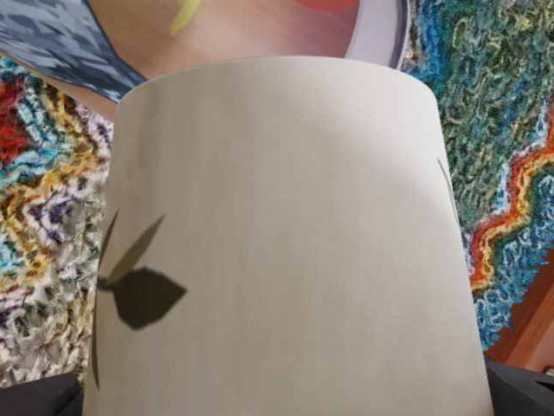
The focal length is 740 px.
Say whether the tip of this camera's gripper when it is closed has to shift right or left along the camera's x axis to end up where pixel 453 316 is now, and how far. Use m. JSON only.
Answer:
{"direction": "right", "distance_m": 0.022}

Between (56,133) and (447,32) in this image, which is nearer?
(56,133)

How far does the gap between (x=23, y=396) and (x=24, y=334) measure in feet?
0.520

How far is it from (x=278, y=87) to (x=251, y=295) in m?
0.028

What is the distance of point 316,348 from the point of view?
0.088 metres

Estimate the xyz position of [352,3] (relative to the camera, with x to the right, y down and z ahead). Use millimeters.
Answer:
(19, -52, 189)

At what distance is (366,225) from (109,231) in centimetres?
3.8

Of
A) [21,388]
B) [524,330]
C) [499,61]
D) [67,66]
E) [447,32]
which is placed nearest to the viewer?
[21,388]

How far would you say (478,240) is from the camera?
16.48 inches

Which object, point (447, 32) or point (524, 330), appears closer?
point (447, 32)

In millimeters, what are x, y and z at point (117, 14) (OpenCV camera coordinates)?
(-35, -42, 162)

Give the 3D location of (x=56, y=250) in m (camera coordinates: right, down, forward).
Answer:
(-0.075, 0.015, 0.253)

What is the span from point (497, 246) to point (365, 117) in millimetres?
355

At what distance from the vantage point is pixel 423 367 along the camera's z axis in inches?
3.61

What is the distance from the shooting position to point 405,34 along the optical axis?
195 mm

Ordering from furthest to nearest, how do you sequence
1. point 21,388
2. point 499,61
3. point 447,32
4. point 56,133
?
point 499,61
point 447,32
point 56,133
point 21,388

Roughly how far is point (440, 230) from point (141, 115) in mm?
45

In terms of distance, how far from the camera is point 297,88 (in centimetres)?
9.8

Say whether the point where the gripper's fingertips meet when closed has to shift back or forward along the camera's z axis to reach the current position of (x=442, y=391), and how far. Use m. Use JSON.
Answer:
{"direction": "back", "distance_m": 0.030}

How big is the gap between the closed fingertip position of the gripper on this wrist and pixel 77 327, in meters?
0.162

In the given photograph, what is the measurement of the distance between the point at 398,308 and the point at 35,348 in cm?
20.1

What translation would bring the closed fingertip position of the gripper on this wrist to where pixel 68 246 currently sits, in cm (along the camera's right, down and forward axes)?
(-7.2, -1.7, 13.1)

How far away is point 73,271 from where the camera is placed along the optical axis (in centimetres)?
25.9

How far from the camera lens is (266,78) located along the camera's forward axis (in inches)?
3.86

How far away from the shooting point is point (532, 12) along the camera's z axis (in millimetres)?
355

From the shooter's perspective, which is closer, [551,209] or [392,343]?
[392,343]

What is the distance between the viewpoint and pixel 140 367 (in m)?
0.093
